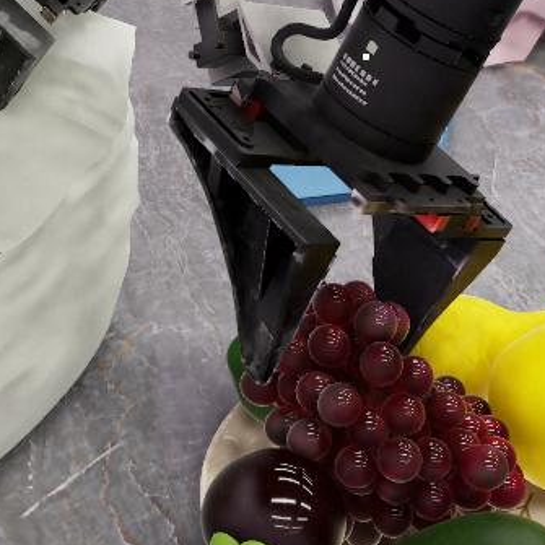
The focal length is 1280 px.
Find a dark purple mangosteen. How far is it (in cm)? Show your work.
Pixel: (270, 532)
Opposite edges: (200, 520), (346, 520)
Apparent size = 346 - 200 = 146 px
Actual size ~ 6.3 cm
Depth = focal length * actual size / apparent size = 1280 * 6.3 / 146 = 55.2 cm
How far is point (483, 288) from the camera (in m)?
0.76
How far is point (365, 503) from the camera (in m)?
0.57
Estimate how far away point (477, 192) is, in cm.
56.7
